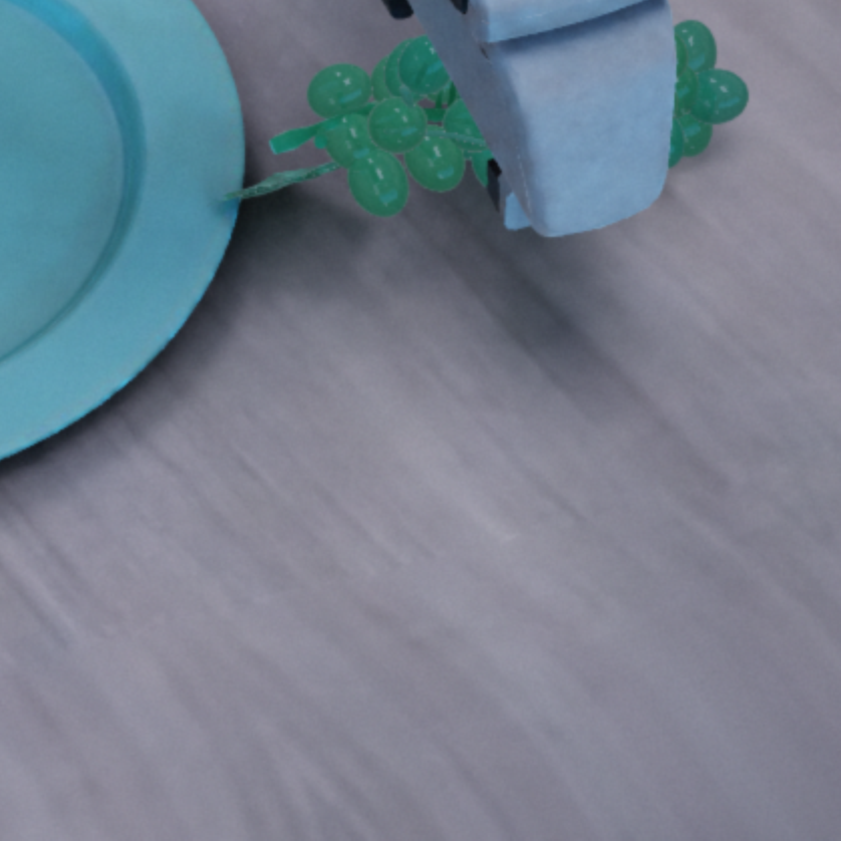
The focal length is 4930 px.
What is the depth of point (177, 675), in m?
1.401
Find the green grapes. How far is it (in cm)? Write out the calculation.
Position in the image: (362, 135)
Edge pixels: (320, 70), (365, 210)
Span in pixels = √((365 - 320)² + (210 - 70)²) = 147 px
Physical span ≈ 4.4 cm
Distance from the camera = focal length · physical span / span in pixels = 4930 · 4.4 / 147 = 147.6 cm
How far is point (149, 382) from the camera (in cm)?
146.6
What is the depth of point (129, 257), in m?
1.479
